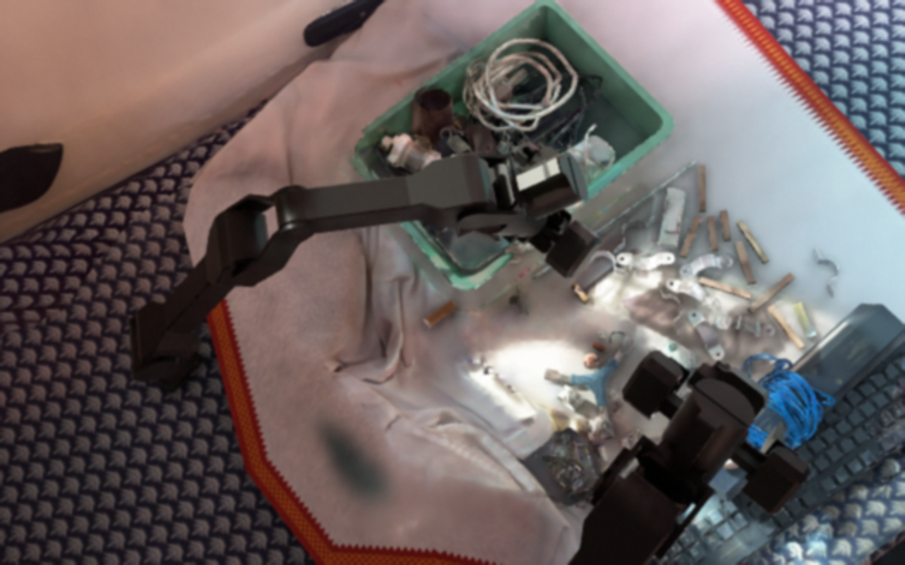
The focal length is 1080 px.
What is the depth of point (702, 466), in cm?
92.2
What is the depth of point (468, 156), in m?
1.150
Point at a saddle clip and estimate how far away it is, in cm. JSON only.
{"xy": [680, 287], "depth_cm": 145.3}
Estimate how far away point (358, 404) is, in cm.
136.5
